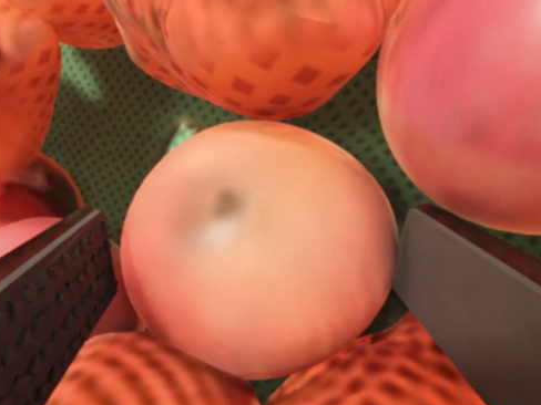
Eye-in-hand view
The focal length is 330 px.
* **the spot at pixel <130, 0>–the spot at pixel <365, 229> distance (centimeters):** 8.9
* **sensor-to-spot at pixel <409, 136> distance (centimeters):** 8.0
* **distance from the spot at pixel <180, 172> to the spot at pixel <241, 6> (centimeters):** 3.9
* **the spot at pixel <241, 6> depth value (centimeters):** 7.5
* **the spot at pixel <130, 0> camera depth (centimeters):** 9.5
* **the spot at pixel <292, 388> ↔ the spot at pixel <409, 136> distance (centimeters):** 7.2
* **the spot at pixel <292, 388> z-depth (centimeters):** 8.8
